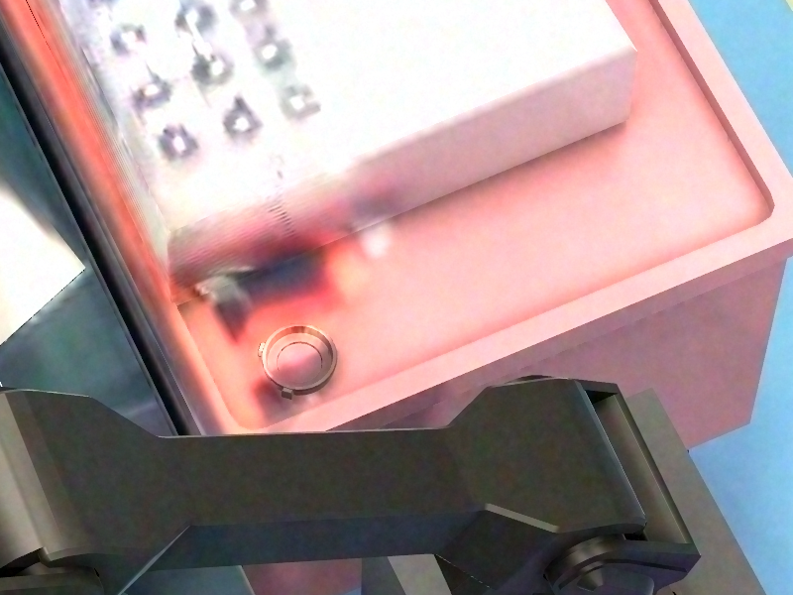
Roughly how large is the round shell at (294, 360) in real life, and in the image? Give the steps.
Real size ≈ 3.8 cm
Edges: (266, 375), (333, 342)
Apparent size = √((333 − 266)² + (375 − 342)²) = 75 px
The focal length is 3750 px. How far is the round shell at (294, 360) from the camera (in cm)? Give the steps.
Distance = focal length × real size ÷ apparent size = 3750 × 3.8 ÷ 75 = 190.0 cm
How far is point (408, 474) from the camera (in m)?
1.430
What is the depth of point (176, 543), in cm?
136.3
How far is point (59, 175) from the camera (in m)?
2.076
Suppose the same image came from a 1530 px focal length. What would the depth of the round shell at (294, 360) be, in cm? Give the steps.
Distance = focal length × real size ÷ apparent size = 1530 × 3.8 ÷ 75 = 77.5 cm
